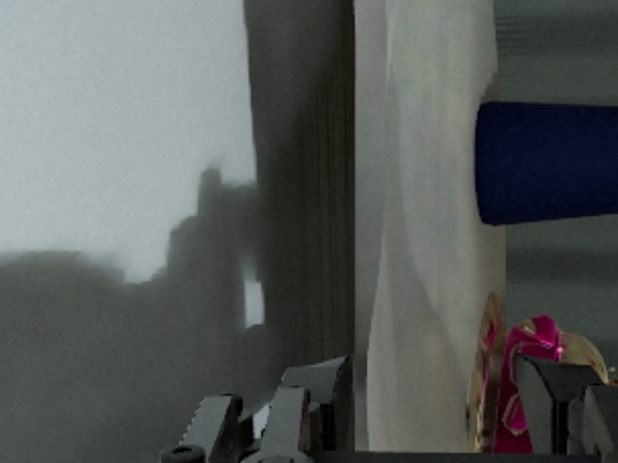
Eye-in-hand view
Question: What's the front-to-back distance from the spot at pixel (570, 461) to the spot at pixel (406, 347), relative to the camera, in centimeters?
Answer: 24.0 cm

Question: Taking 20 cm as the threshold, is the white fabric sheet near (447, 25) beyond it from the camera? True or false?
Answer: true

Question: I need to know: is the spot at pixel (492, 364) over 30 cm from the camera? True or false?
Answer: true

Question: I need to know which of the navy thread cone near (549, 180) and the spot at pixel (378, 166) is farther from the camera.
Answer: the navy thread cone near (549, 180)

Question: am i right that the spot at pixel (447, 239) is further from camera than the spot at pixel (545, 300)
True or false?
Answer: false

